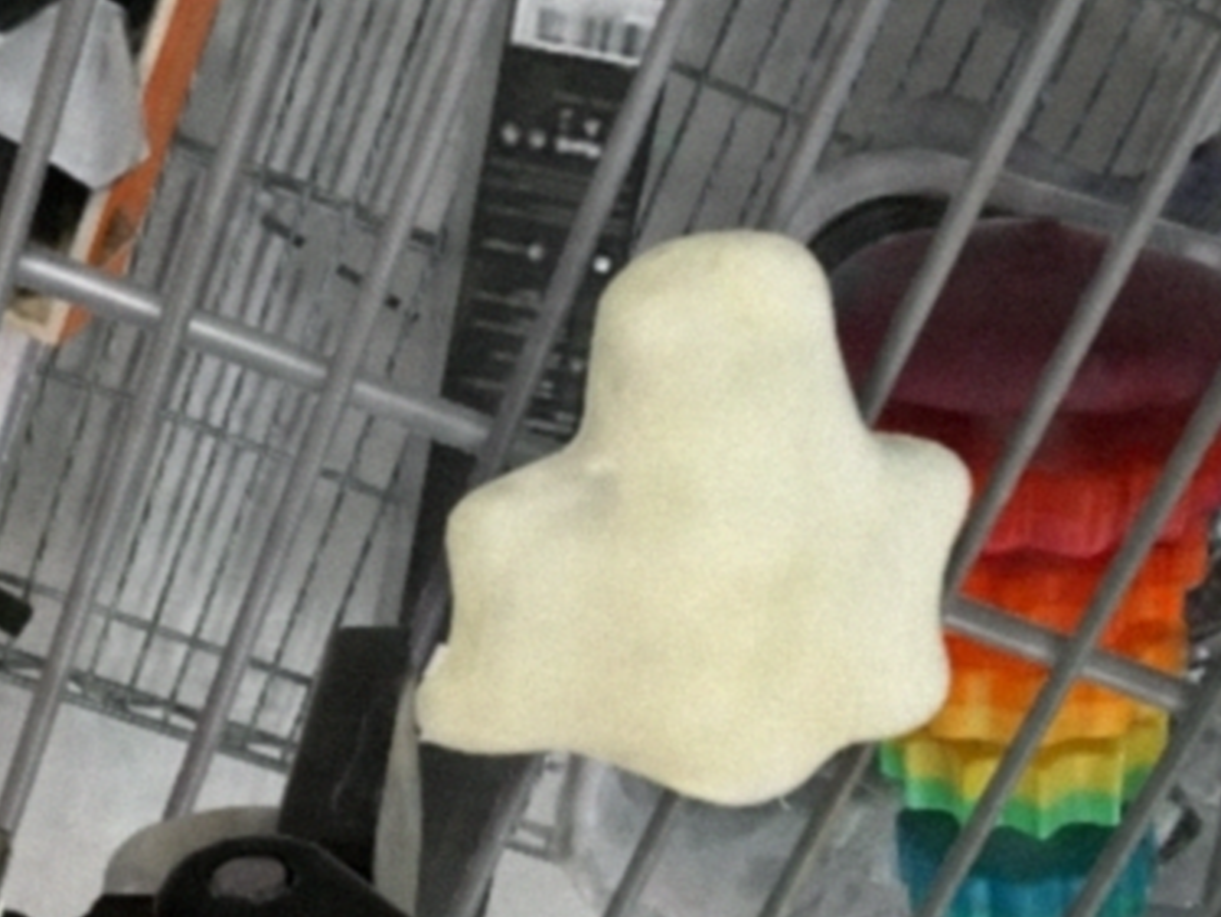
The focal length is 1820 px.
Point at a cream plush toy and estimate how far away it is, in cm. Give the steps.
Position in the image: (661, 644)
Edges: (665, 785), (767, 232)
Size in pixels = √((767 − 665)² + (785 − 232)²) = 562 px
Physical size ≈ 6.2 cm
Distance from the camera = focal length × physical size / size in pixels = 1820 × 6.2 / 562 = 20.1 cm
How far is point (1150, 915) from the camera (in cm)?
85.2
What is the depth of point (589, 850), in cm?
76.9
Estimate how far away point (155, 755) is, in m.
1.046
